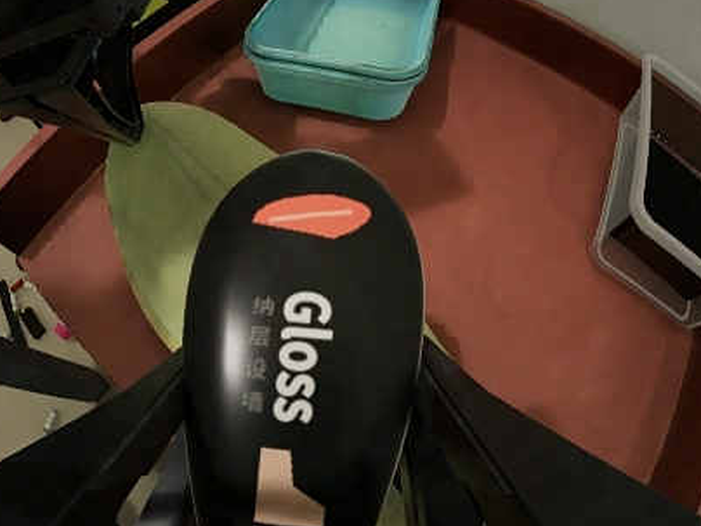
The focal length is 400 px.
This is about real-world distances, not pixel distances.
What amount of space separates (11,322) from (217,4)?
71.9 centimetres

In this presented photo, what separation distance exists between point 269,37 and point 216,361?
25.2cm

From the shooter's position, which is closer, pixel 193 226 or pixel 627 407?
pixel 193 226

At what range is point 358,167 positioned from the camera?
9.0cm

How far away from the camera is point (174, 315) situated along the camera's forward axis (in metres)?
0.145

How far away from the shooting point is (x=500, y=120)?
263 millimetres

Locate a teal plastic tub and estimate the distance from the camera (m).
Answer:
(380, 2), 0.307 m

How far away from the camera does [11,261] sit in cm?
61.9

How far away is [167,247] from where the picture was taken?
0.461 feet

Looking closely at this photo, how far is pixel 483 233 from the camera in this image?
0.227m

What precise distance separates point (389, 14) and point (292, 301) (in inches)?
12.78

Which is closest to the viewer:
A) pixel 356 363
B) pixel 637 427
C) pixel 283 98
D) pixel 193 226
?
pixel 356 363

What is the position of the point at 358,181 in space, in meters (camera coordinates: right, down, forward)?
(0.002, -0.018, 0.087)

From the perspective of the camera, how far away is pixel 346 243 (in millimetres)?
81

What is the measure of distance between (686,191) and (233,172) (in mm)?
298

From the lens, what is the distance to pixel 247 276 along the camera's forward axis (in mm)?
76

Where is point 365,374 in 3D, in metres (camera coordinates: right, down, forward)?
(0.003, 0.021, 0.072)

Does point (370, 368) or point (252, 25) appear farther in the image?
point (252, 25)

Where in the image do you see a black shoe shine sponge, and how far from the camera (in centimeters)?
(316, 361), 7.2 centimeters
